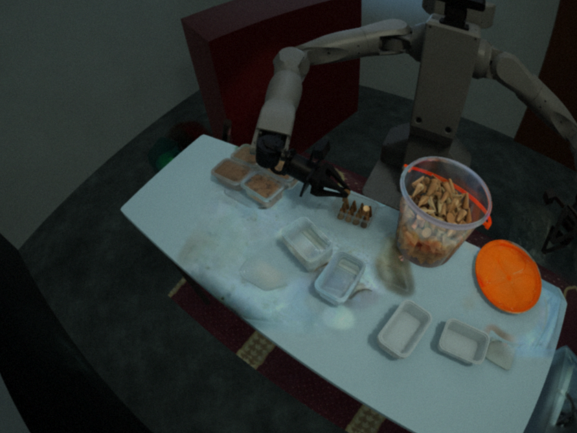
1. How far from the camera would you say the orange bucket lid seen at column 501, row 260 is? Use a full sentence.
The camera is separated from the orange bucket lid seen at column 501, row 260 by 0.644 m.
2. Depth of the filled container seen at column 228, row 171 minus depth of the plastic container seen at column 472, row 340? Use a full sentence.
The filled container seen at column 228, row 171 is farther from the camera than the plastic container seen at column 472, row 340 by 0.327 m.
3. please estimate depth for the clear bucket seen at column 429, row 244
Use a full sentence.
From where the picture was taken, the clear bucket seen at column 429, row 244 is about 0.594 m away.
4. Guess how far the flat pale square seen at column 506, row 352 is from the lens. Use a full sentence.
From the viewpoint of this photo, the flat pale square seen at column 506, row 352 is 0.509 m away.
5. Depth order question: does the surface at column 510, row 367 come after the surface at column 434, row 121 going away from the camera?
No.
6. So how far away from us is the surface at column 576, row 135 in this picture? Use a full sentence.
From where the picture was taken, the surface at column 576, row 135 is about 0.732 m away.
